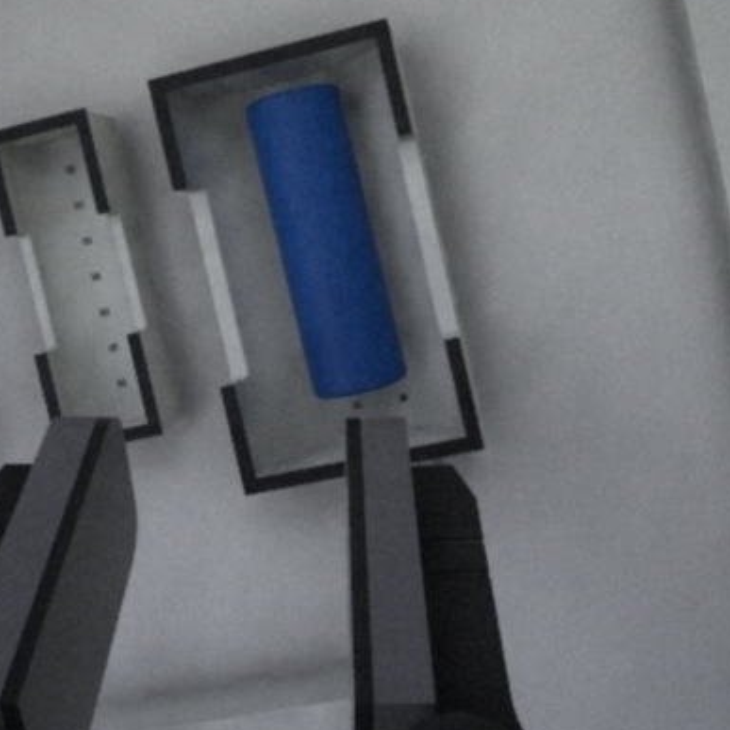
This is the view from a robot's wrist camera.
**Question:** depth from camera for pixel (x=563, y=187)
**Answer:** The z-distance from the camera to pixel (x=563, y=187) is 16.3 cm.

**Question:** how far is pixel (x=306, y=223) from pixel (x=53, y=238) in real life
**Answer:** Pixel (x=53, y=238) and pixel (x=306, y=223) are 5.0 cm apart.

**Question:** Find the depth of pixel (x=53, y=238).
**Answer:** In camera coordinates, pixel (x=53, y=238) has a depth of 17.0 cm.

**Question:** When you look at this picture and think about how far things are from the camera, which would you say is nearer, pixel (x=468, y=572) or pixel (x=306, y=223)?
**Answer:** In this photo, of pixel (x=468, y=572) and pixel (x=306, y=223), the one closer to the camera is pixel (x=468, y=572).

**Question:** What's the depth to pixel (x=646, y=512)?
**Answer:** Pixel (x=646, y=512) lies at roughly 17.0 cm from the camera.

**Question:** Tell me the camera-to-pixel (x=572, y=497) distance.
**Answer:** Pixel (x=572, y=497) sits 17.2 cm from the camera.

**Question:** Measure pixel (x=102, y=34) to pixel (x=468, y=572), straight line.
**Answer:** The estimated distance from pixel (x=468, y=572) to pixel (x=102, y=34) is 11.9 cm.

